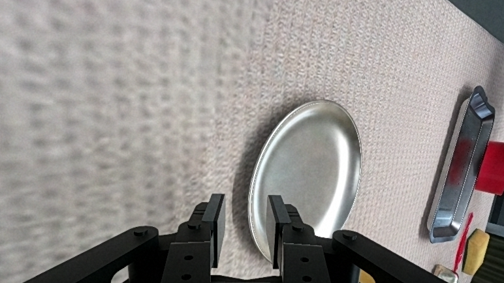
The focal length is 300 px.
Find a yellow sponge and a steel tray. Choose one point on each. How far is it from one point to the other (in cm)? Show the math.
Yellow sponge: pixel (473, 263), depth: about 70.7 cm
Steel tray: pixel (449, 208), depth: about 54.5 cm
Difference in the image plane: about 22.1 cm
Depth difference = 70.7 - 54.5 = 16.2 cm
Straight-line distance = sqrt(difference in the image plane^2 + depth difference^2) = sqrt(22.1^2 + 16.2^2) = 27.4 cm
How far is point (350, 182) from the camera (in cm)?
28.5
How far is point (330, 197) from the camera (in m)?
0.280
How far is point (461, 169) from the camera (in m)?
0.538
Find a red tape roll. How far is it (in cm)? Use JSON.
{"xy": [503, 159], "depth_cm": 53.7}
